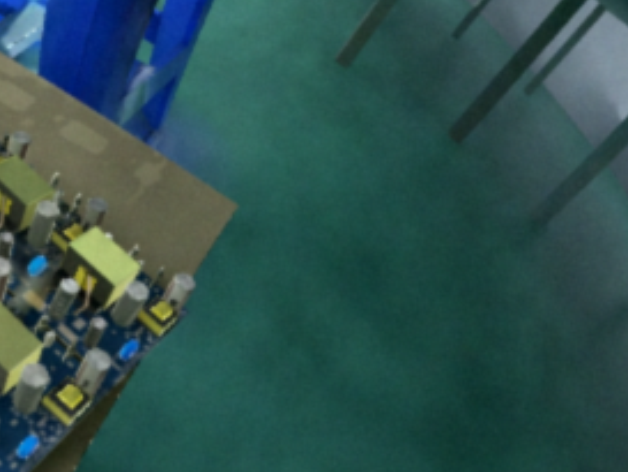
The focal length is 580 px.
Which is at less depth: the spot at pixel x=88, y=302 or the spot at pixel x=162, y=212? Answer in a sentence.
The spot at pixel x=88, y=302 is in front.
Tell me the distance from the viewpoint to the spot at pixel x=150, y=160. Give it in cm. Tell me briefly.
About 27.3cm from the camera.
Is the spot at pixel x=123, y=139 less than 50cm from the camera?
Yes.
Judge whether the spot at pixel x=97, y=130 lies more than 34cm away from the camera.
No.
